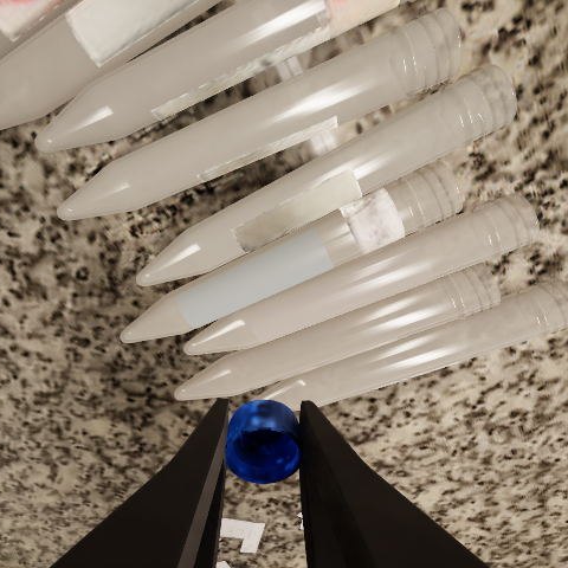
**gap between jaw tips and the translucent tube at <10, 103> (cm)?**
Something like 10.6 cm.

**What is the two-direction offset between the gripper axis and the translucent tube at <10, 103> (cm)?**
The gripper should go 6.5 cm left and 7.9 cm up.

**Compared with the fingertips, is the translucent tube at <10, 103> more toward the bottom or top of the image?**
The translucent tube at <10, 103> is nearer the top of the image than the fingertips.

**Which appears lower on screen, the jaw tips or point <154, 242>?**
The jaw tips are lower in the 2D image.

